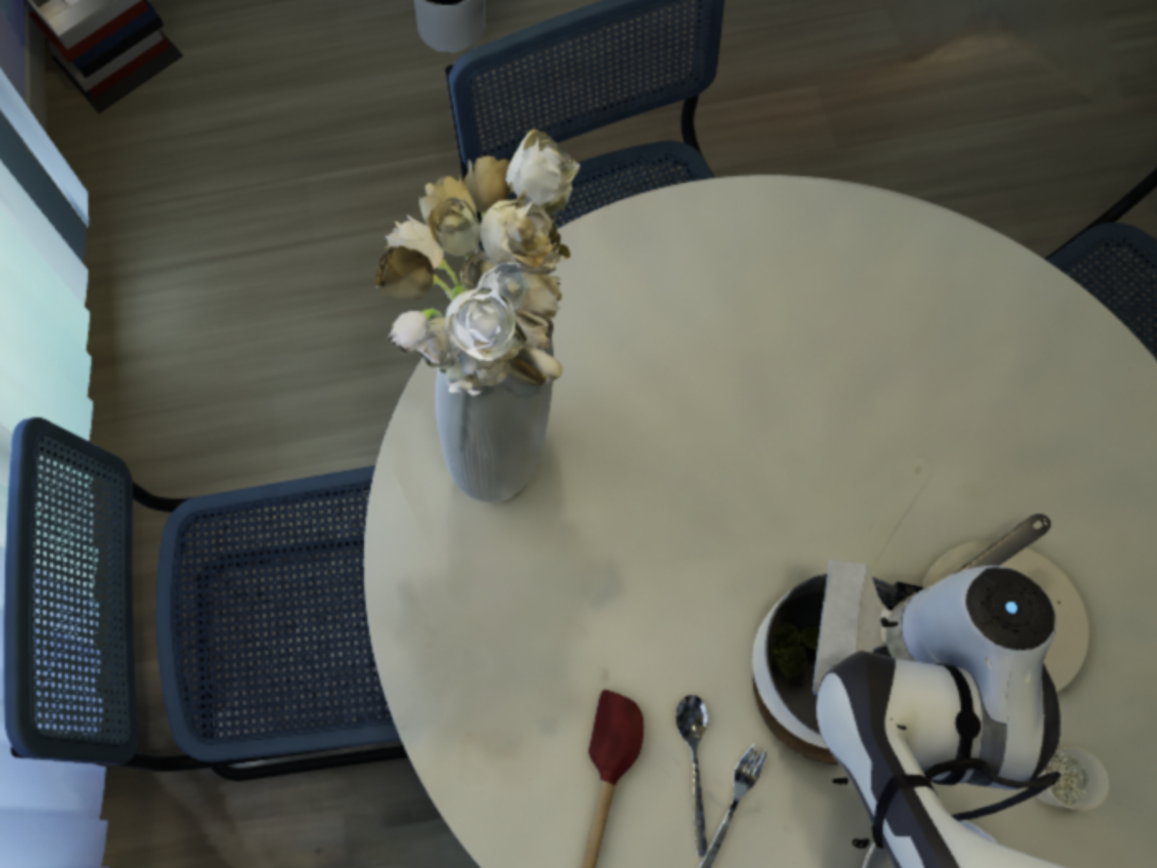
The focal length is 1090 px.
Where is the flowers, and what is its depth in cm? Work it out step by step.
Location: (509, 286)
Edges: (462, 392), (483, 156)
Span in pixels = √((483 - 462)² + (392 - 156)²) = 237 px
Real span ≈ 21.4 cm
Distance = focal length · real span / span in pixels = 1090 · 21.4 / 237 = 98.4 cm
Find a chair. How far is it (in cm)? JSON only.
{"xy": [1137, 246], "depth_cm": 186.8}
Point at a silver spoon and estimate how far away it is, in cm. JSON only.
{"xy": [694, 727], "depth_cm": 135.3}
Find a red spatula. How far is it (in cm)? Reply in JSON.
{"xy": [622, 724], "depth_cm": 134.9}
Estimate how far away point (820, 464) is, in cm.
146.1
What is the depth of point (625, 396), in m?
1.518
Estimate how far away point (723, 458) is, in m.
1.475
